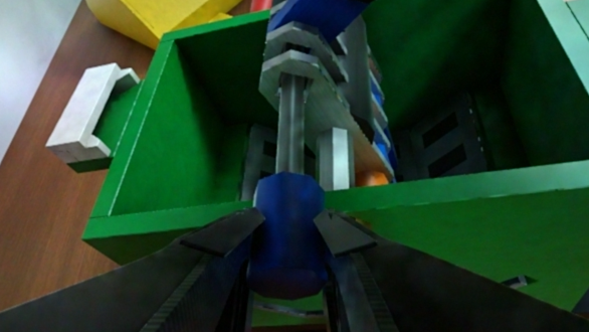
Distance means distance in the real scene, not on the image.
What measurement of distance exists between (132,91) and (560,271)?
0.182m

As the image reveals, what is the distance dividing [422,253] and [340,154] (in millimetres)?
84

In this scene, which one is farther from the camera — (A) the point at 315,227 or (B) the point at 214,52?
(B) the point at 214,52

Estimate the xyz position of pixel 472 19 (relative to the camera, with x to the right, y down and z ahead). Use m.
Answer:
(0.080, -0.065, 0.181)

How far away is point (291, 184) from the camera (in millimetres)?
91

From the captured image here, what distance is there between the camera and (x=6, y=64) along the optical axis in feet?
1.355

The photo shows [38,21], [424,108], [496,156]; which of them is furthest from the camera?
[38,21]

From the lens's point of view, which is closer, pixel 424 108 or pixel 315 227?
pixel 315 227

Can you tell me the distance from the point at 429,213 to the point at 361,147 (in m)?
0.042

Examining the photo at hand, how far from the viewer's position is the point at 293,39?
130 mm

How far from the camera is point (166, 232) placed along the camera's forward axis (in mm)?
131

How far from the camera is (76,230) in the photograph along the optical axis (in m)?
0.303

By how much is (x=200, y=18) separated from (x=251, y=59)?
23.6cm

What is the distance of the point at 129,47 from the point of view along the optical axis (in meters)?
0.443

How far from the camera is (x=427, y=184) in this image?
0.370ft

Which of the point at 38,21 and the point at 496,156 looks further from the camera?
the point at 38,21

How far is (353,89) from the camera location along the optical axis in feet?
0.467

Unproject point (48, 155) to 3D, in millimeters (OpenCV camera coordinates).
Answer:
(-217, -9, 368)

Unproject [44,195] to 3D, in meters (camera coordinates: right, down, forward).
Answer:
(-0.202, 0.024, 0.337)

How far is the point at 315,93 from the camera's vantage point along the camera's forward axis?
12.8 cm

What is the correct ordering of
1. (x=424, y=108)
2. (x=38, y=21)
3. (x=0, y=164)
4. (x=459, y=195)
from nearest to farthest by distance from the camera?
(x=459, y=195) → (x=424, y=108) → (x=0, y=164) → (x=38, y=21)

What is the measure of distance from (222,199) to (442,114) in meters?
0.124

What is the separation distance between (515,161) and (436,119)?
5.1 centimetres
